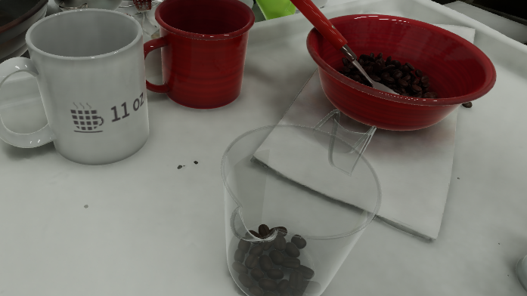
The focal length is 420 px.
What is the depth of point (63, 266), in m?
0.262
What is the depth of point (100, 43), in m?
0.348
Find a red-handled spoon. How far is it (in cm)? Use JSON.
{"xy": [302, 6], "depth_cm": 39.6}
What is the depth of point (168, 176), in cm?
32.8
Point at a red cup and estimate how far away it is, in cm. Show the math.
Location: (190, 72)
Opposite edges: (149, 40), (244, 59)
Size in pixels = sqrt((244 - 149)^2 + (59 - 40)^2) = 97 px
True size ≈ 8.8 cm
Depth = focal length * true size / size in pixels = 420 * 8.8 / 97 = 38.1 cm
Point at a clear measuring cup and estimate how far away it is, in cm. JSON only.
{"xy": [315, 204], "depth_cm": 26.7}
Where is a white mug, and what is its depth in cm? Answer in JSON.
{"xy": [77, 63], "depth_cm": 27.2}
